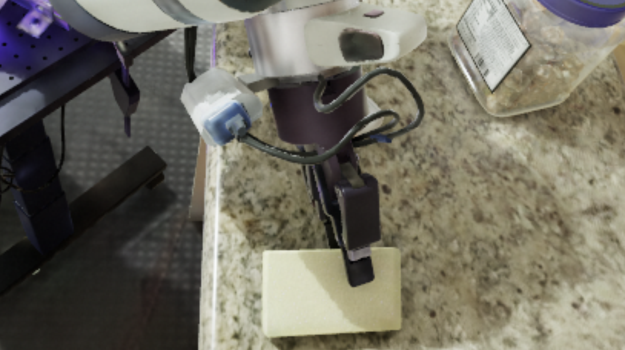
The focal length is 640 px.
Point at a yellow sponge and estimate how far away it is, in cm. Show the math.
Location: (306, 309)
Edge pixels: (262, 294), (400, 290)
Apparent size = sqrt((400 - 262)**2 + (294 - 290)**2) = 138 px
True size ~ 11.7 cm
Distance = focal length * true size / apparent size = 640 * 11.7 / 138 = 54.3 cm
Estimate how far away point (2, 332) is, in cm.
135.4
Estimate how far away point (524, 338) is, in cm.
57.7
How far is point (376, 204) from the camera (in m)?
0.461
